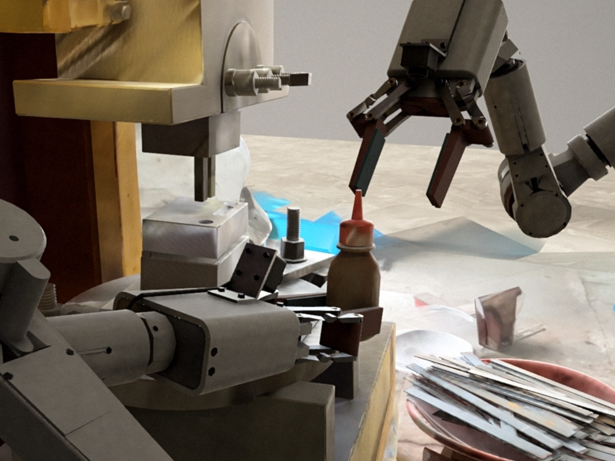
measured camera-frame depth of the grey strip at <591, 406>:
112.7 centimeters.
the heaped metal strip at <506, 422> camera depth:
108.0 centimeters.
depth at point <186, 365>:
39.0 centimeters.
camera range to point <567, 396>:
116.6 centimeters.
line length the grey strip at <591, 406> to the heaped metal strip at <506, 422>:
15.5 centimeters.
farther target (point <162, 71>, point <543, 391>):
Point <543, 391>.
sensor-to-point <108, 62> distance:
50.3 centimeters.
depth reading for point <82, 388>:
27.3 centimeters.
